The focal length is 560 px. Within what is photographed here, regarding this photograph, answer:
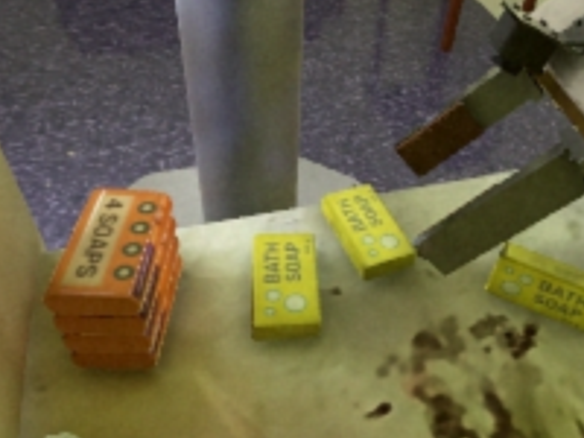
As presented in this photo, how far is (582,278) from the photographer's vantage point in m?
0.304

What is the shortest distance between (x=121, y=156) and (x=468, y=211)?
70.57 inches

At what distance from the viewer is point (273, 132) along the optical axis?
80.8 centimetres

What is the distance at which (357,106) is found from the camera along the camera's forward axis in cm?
216.0

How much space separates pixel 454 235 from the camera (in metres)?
0.249

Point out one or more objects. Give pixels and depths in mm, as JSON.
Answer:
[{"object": "yellow soap", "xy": [284, 258], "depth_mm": 346}]

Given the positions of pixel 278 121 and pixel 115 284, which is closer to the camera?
pixel 115 284

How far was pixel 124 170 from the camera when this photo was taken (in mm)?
1873

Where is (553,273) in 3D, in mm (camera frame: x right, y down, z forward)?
(155, 32, 308)

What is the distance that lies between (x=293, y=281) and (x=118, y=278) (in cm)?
9.8

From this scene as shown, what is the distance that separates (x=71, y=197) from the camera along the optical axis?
1.790m

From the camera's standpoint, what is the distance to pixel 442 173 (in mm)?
1893

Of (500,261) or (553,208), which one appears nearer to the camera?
(553,208)

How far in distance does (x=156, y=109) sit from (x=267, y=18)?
4.882ft

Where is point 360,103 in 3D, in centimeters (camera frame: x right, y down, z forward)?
(28.2, -45.5, 217.4)

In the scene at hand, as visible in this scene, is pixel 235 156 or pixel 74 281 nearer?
pixel 74 281

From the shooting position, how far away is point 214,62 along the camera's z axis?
2.381ft

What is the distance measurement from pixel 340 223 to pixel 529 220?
0.487 ft
